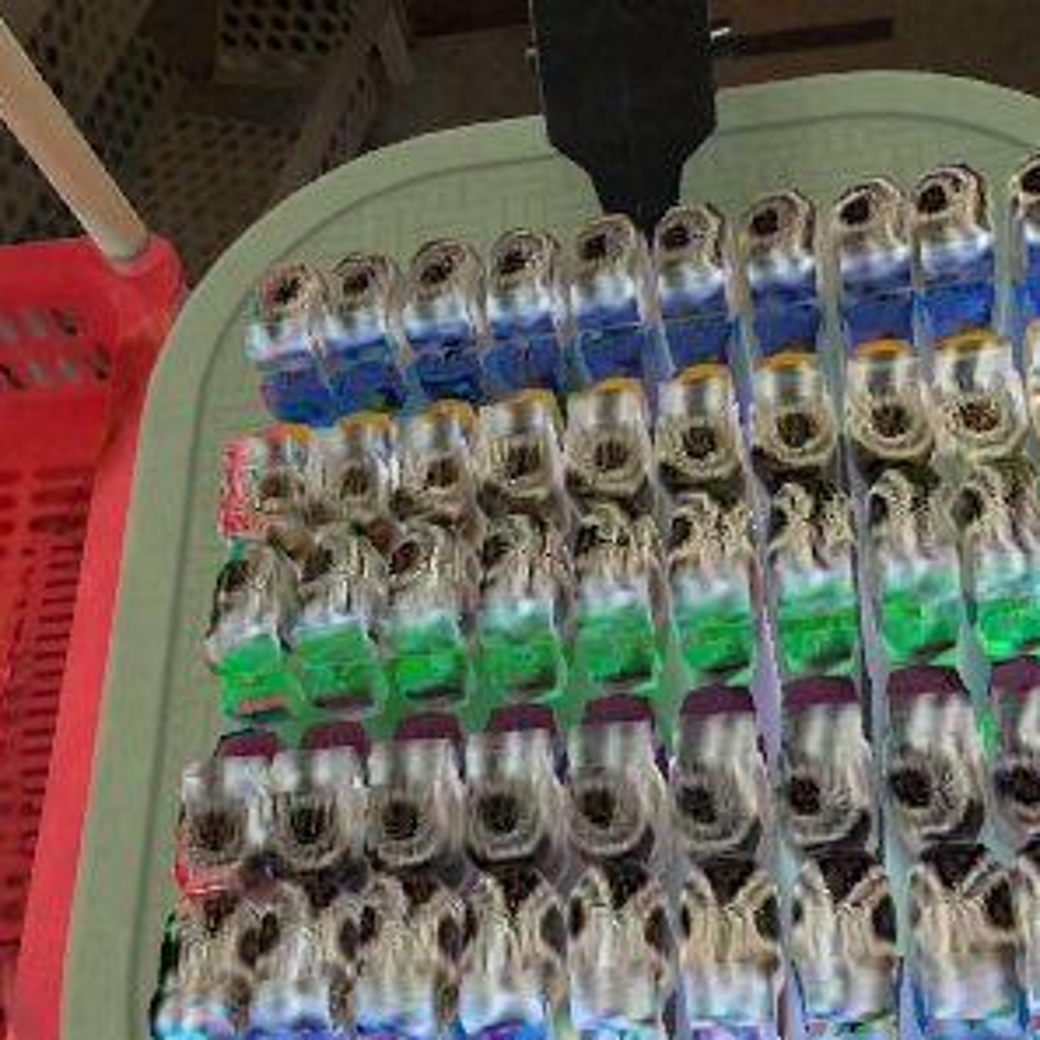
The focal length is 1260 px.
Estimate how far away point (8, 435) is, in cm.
71.4
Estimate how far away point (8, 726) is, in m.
0.64
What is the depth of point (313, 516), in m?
0.18
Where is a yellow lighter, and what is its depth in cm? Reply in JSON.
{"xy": [968, 418], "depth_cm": 16.2}
